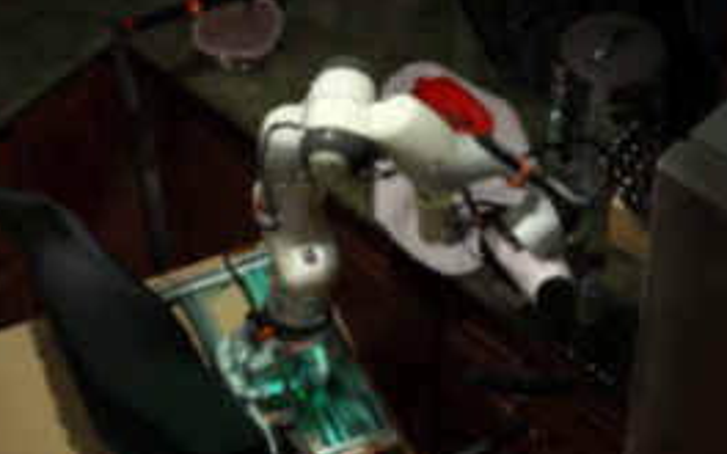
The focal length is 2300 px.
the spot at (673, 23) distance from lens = 14 ft
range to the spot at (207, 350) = 14 ft
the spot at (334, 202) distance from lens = 14 ft
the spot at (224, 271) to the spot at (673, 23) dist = 3 ft
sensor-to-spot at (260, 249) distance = 14 ft
